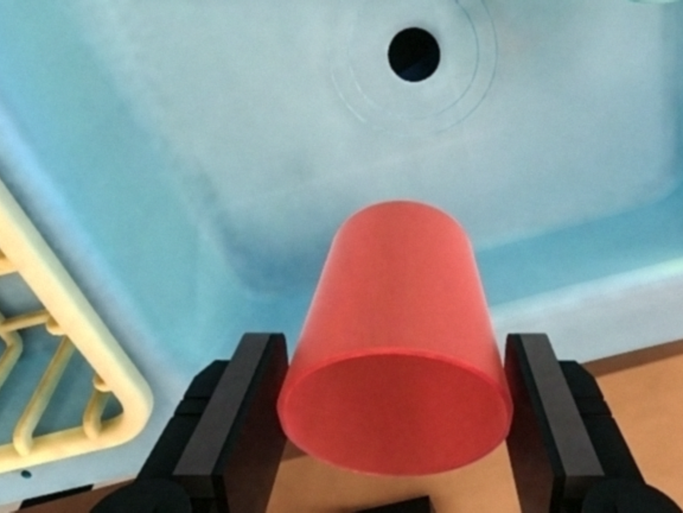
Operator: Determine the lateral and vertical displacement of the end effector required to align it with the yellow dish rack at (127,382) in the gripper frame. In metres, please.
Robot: Shift 0.088 metres to the left and 0.046 metres down.
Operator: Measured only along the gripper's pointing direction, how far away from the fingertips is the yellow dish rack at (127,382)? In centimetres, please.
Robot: That'd be 6.1 centimetres.
